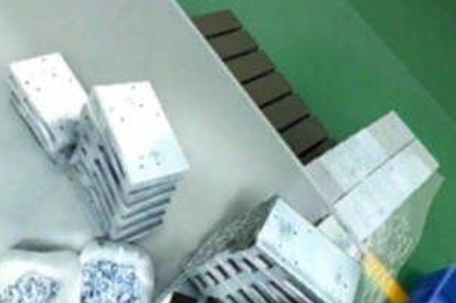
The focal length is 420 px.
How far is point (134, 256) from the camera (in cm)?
56.0
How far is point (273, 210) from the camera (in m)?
0.495
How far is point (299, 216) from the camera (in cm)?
50.8
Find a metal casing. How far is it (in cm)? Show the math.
Location: (321, 277)
Opposite edges: (261, 225), (352, 302)
Apparent span = sqrt((352 - 261)^2 + (302 - 225)^2) = 119 px
Real span ≈ 13.7 cm
Depth = focal length * real span / apparent span = 420 * 13.7 / 119 = 48.4 cm
